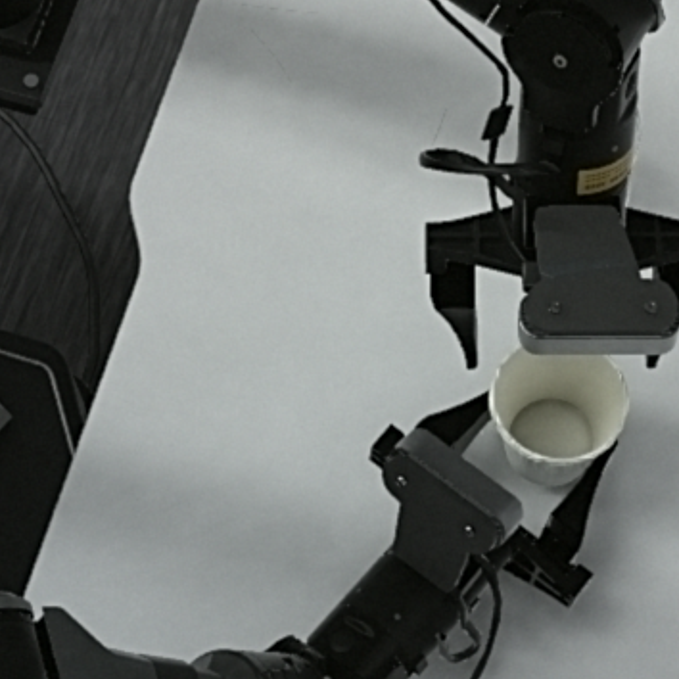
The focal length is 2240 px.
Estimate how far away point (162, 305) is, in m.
1.358
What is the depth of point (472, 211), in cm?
139.4
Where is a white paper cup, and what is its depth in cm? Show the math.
Location: (547, 417)
Endpoints: (491, 397), (627, 415)
Apparent size = sqrt((627 - 491)^2 + (415 - 397)^2) = 137 px
True size: about 7.7 cm
Distance = focal length * true size / apparent size = 2240 * 7.7 / 137 = 125.9 cm
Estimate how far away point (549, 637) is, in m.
1.293
